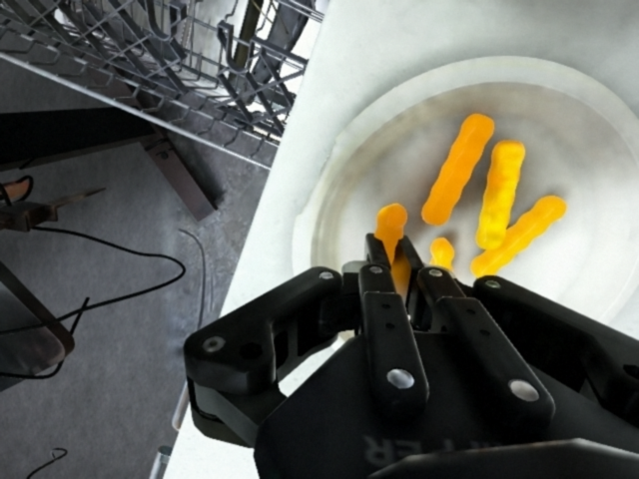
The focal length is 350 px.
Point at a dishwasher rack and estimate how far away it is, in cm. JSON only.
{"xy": [282, 27], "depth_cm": 43.2}
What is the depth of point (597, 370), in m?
0.090
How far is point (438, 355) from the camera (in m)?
0.090
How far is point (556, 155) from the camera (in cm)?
16.8
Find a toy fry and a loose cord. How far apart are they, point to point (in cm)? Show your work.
Toy fry: at (389, 226), depth ≈ 15.2 cm
Loose cord: at (16, 330), depth ≈ 36.7 cm
Offset in the image plane ≈ 36.4 cm
Depth offset = 36.7 - 15.2 = 21.5 cm
Straight-line distance = √(offset in the image plane² + depth offset²) = √(36.4² + 21.5²) = 42.3 cm
